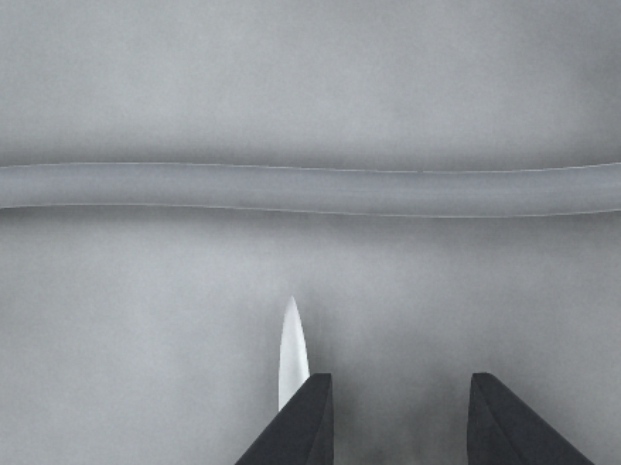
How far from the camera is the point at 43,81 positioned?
122 millimetres

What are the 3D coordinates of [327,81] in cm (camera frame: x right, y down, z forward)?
(0.3, -2.6, 11.8)

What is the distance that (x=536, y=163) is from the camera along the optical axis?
11.4 cm

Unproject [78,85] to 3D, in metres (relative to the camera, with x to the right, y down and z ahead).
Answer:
(-0.039, -0.025, 0.121)

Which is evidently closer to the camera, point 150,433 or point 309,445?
point 309,445

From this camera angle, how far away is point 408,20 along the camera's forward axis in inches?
4.62

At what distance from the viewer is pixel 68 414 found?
11.8cm

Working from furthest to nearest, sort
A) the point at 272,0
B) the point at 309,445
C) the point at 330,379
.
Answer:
the point at 272,0
the point at 330,379
the point at 309,445

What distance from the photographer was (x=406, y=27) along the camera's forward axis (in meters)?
0.117

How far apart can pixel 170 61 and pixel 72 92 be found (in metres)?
0.017

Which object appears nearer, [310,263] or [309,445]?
[309,445]

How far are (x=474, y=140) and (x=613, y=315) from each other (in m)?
0.037

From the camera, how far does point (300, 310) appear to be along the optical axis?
11.6cm

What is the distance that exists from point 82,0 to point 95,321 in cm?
5.5

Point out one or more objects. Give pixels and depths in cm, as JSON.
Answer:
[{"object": "translucent hose", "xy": [320, 190], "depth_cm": 9.7}]

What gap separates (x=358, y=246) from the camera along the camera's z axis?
116 millimetres

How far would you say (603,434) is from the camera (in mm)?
111

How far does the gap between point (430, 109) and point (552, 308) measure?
39 millimetres
